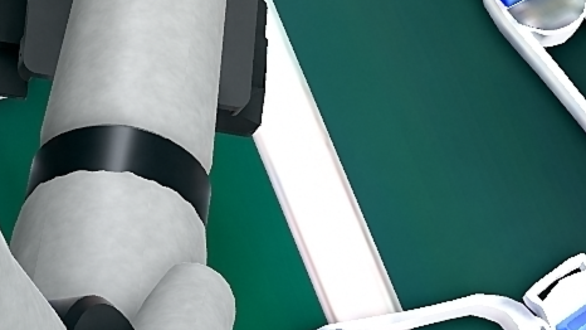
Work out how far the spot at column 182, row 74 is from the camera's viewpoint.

Estimated at 99 cm.

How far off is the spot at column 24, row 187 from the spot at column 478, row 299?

They're about 23 cm apart.

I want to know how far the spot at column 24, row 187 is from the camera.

133 cm from the camera.

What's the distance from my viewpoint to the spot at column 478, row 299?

The depth is 136 cm.

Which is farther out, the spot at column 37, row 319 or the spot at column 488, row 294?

The spot at column 488, row 294 lies farther out.

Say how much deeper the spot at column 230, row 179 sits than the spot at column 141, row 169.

Depth difference is 42 cm.

